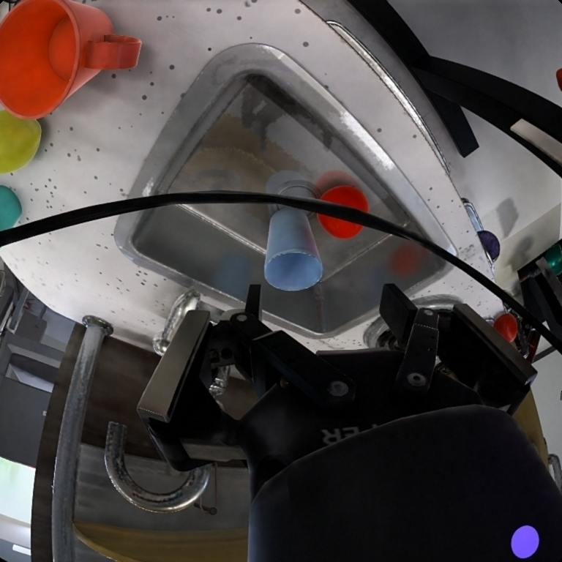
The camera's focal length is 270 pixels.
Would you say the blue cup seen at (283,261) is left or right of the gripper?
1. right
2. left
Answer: 2.
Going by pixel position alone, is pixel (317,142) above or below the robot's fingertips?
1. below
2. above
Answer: 2.
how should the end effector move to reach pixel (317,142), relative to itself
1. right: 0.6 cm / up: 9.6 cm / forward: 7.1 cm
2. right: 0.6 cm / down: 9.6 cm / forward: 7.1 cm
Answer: 1.
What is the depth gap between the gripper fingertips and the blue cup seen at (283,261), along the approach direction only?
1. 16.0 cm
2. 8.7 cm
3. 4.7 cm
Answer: 2.
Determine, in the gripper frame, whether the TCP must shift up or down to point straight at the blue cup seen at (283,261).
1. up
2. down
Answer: 2.
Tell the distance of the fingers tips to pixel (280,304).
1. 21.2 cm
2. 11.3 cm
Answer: 2.
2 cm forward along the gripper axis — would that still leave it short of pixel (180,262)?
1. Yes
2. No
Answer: 1.
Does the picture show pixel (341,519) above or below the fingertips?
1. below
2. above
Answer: 1.
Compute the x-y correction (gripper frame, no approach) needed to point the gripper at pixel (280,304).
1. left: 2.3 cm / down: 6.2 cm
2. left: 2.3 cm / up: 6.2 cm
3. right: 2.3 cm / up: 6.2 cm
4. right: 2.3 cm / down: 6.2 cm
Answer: 1.
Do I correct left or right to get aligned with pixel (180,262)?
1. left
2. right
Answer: 1.
